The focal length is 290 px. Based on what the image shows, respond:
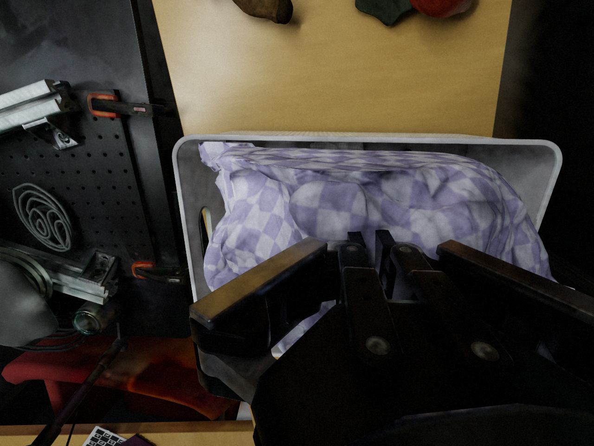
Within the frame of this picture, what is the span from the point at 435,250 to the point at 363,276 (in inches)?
2.26

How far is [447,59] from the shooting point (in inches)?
15.50

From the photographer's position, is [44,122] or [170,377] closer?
[44,122]

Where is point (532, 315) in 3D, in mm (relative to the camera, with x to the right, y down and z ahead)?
(77, 30, 95)

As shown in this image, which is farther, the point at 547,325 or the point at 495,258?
the point at 495,258

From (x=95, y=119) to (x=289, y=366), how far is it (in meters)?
0.492

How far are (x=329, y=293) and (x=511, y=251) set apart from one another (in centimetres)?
13.1

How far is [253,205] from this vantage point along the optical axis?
20.3 cm

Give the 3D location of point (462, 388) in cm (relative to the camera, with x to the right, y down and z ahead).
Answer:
(3.8, 3.8, 6.7)

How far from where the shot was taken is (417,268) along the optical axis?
0.359ft

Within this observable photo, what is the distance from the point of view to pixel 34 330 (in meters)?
0.468

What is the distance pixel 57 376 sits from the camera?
646 millimetres

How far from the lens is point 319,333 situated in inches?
3.23

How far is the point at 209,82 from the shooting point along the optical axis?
0.418 m

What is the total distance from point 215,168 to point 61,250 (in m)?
0.388

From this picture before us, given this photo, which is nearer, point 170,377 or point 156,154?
point 156,154

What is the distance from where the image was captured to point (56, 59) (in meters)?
0.404

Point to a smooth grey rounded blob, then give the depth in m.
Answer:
(35,306), 0.462 m
